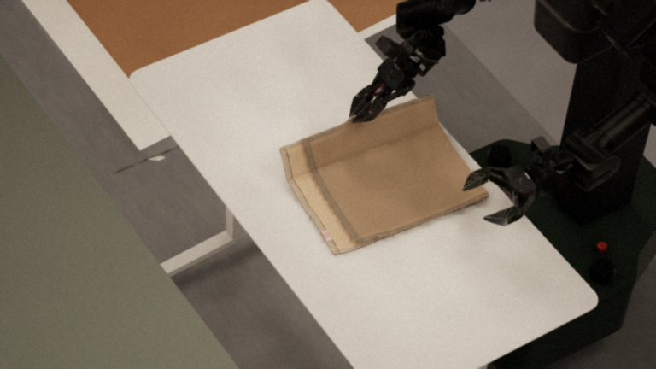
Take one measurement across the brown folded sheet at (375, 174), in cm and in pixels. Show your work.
True span ≈ 41.4 cm
Endpoints: (300, 203), (452, 145)
Apparent span = sqrt((452 - 300)^2 + (203 - 145)^2) = 163 px
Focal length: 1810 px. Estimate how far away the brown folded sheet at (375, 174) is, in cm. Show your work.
Distance from the camera = focal length * true span / apparent span = 1810 * 41.4 / 163 = 459.7 cm
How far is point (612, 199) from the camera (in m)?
4.915
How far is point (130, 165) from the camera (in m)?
5.424
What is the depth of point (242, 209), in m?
4.299
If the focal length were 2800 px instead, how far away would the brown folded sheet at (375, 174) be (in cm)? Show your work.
Distance from the camera = focal length * true span / apparent span = 2800 * 41.4 / 163 = 711.2 cm
